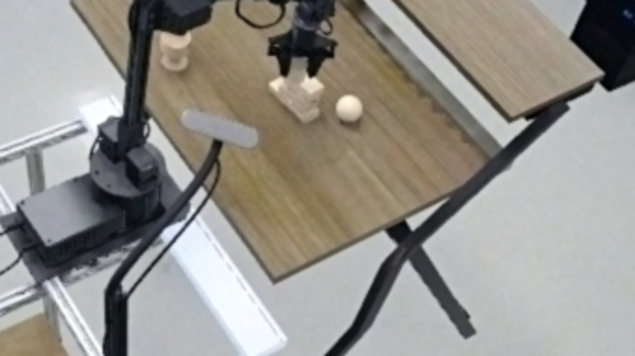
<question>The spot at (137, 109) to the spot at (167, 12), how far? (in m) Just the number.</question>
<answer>0.18</answer>
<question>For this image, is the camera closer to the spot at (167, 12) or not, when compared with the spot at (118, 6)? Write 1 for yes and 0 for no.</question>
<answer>1</answer>
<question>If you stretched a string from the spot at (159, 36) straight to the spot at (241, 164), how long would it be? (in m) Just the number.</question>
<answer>0.29</answer>
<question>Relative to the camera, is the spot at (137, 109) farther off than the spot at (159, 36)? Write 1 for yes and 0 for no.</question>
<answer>0</answer>
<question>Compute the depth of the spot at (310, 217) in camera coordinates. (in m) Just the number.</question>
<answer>1.53</answer>
